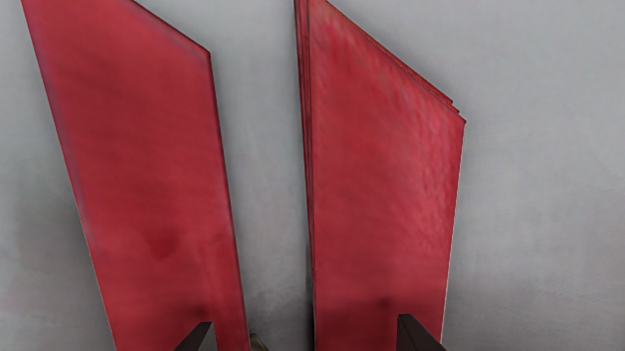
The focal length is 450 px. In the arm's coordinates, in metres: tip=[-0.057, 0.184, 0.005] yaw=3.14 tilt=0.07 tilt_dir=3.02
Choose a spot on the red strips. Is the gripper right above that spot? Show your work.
Red strips: at (371, 143)
Going straight down, the gripper lands at: (302, 292)
Offset right in the image ≈ 0.016 m
Offset up in the image ≈ 0.044 m
Image right, in the arm's axes = (cos(yaw), sin(yaw)) = (cos(3.14), sin(3.14)) = (-1.000, 0.002)
Image up, in the arm's axes = (-sin(yaw), cos(yaw)) = (-0.002, -1.000)
Move = offset right × image right + offset up × image up = 0.016 × (-1.000, 0.002) + 0.044 × (-0.002, -1.000) = (-0.016, -0.044) m
New position = tip + move = (-0.057, 0.184) + (-0.016, -0.044) = (-0.073, 0.140) m
Distance to move = √((-0.016)² + (-0.044)²) = 0.047 m
Lined up (within 0.02 m)? 0.047 ≥ 0.02, so no
